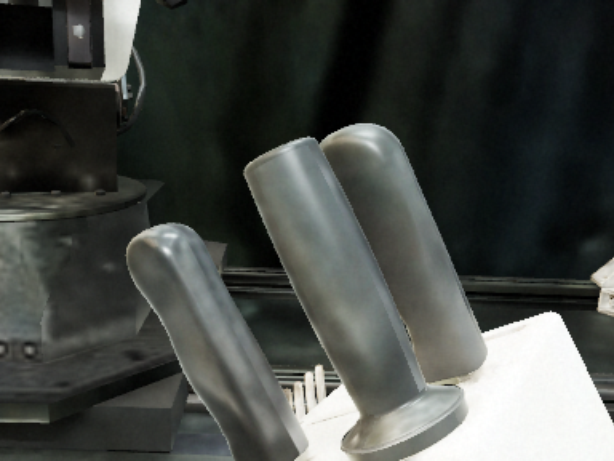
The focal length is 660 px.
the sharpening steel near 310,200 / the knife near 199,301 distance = 3 centimeters
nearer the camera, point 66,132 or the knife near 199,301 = The knife near 199,301
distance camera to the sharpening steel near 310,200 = 11 centimeters
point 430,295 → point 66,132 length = 28 centimeters
